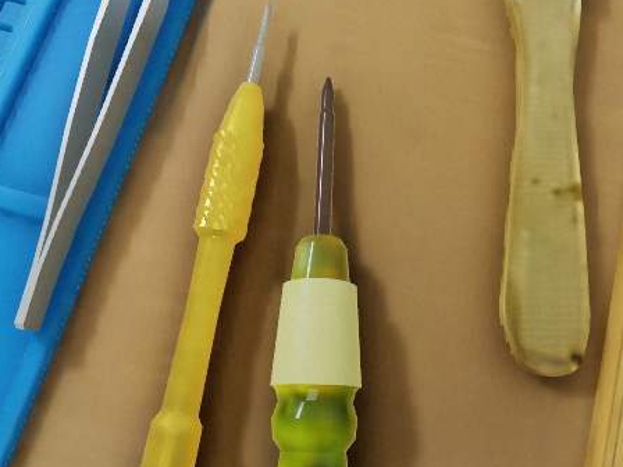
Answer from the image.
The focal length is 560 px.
Tell me if the wooden brush at x=548, y=186 is beyond 17 cm from the camera. (yes/no) -> No
I'm checking: the spot at pixel x=581, y=375 further than 9 cm from the camera? (yes/no) -> Yes
Is the metal tweezers at x=95, y=143 out past 20 cm from the camera? (yes/no) -> No
Can you tell how far the gold screwdriver at x=225, y=177 is from the camera? -> 11.5 cm
At what distance from the camera does the spot at pixel x=203, y=313 appear? -> 11.0 cm
